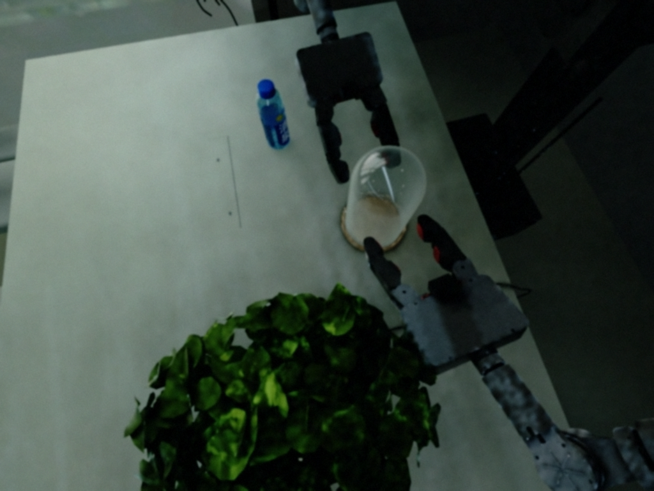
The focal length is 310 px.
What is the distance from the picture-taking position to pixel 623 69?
4.605 ft

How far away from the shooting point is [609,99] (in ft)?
4.89

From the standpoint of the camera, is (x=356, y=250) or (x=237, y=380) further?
(x=356, y=250)

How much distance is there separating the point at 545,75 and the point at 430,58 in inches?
51.60

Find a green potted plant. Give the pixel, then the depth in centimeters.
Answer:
(274, 402), 43.5 centimeters

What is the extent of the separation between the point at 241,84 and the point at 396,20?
58.1cm

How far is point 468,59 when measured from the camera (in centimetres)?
196.6

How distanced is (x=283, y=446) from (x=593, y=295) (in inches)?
68.63

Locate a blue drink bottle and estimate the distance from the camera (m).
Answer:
(278, 124), 0.796 m

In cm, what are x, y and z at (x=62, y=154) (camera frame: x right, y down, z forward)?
(-76.8, -26.4, 89.6)

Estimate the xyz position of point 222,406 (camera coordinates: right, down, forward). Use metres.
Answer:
(-0.154, 0.236, 0.455)

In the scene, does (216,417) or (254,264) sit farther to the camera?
(254,264)

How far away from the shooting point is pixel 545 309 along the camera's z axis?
148.6 cm

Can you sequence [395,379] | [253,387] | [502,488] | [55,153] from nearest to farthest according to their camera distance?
[253,387] → [395,379] → [502,488] → [55,153]

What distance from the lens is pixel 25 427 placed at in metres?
0.68

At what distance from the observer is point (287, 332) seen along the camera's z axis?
1.566ft

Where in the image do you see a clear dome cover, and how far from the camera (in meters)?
(398, 171), 0.554 meters

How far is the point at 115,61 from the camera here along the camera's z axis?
1.00 metres

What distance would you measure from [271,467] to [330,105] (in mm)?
695

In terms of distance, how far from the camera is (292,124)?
927 millimetres
